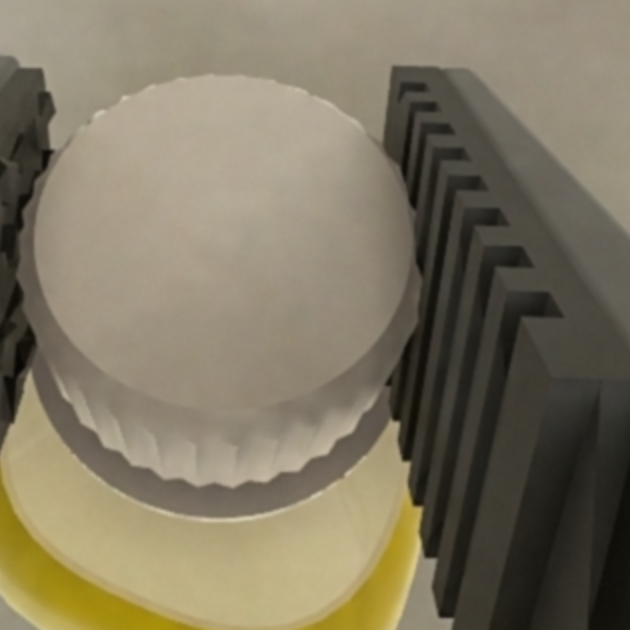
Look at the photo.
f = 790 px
<question>Estimate how far from the lens the spot at pixel <317, 237> is. (Unit: millimeters)</question>
<answer>57</answer>
<question>Estimate how far from the lens the spot at pixel <19, 25> is. (Unit: millimeters)</question>
<answer>124</answer>
<question>Estimate how far from the lens the spot at pixel <43, 111> is. (Unit: millimeters)</question>
<answer>61</answer>
<question>Estimate how far from the lens the spot at pixel <407, 237> is. (Unit: millimeters)</question>
<answer>58</answer>
<question>Estimate how far from the lens the spot at pixel <111, 597> is. (Unit: millimeters)</question>
<answer>83</answer>
<question>Estimate how far from the lens the spot at pixel <527, 377> is. (Unit: millimeters)</question>
<answer>38</answer>
<question>Give me the range from the camera to the spot at pixel <343, 451>. (Unit: millimeters)</question>
<answer>68</answer>
<question>I'm wondering how far the spot at pixel <43, 111> is from the spot at pixel <527, 377>. (Unit: millimeters)</question>
<answer>43</answer>
